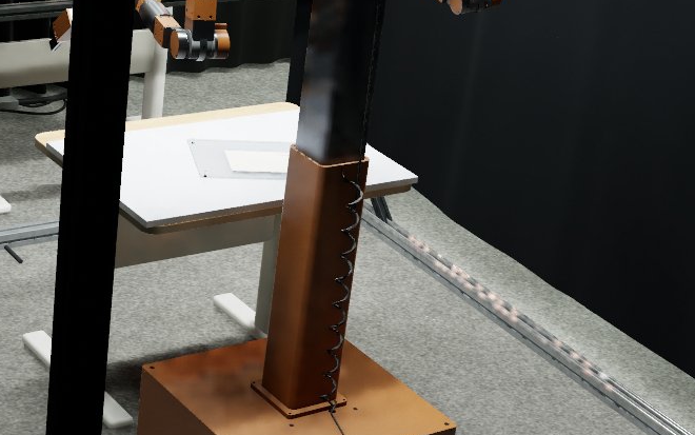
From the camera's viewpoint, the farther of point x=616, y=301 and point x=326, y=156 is point x=616, y=301.
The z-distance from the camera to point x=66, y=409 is 3.04 m.
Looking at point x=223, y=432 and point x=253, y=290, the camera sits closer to point x=223, y=432.
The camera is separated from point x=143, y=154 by 4.44 m.
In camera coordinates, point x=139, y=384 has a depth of 4.77 m.
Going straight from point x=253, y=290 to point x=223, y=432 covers 1.32 m.
